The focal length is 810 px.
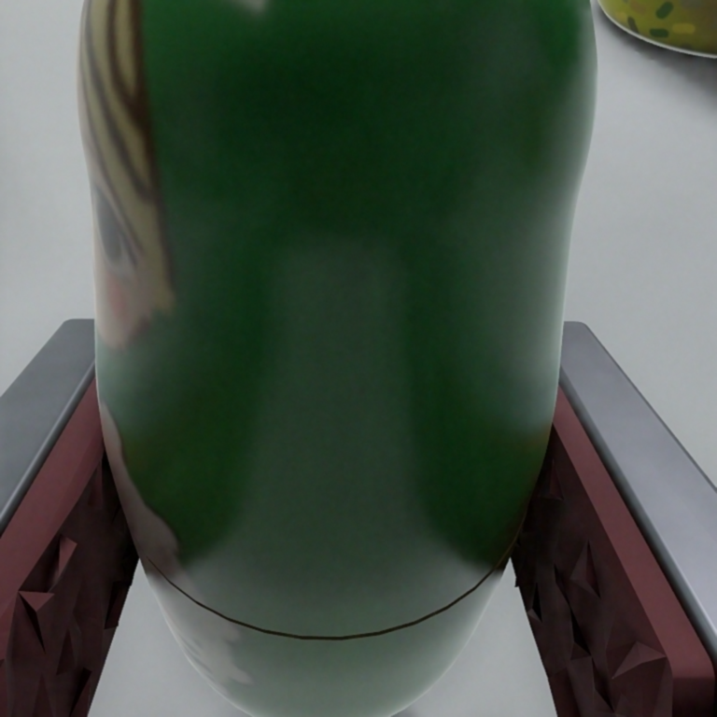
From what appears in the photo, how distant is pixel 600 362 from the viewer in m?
0.065

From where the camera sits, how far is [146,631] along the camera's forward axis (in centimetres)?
10.3

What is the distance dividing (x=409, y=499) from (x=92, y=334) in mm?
37

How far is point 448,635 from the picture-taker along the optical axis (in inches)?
2.27

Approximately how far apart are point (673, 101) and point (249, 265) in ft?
0.651

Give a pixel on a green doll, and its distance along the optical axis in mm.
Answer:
(345,168), 31 mm

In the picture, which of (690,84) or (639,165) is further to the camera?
(690,84)

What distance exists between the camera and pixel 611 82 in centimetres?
21.0

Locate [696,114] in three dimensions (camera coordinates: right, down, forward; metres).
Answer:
(0.083, -0.060, 0.199)

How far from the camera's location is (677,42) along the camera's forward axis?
218 mm

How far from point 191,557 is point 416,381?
2.0cm

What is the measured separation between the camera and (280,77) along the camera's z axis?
30mm

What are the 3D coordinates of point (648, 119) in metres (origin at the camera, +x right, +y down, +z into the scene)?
(0.070, -0.058, 0.197)

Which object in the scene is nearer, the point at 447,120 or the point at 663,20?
the point at 447,120

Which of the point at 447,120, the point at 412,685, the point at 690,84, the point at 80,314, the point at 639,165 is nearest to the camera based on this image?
the point at 447,120

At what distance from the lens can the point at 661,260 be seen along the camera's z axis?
158 millimetres

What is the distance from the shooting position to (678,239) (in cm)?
16.3
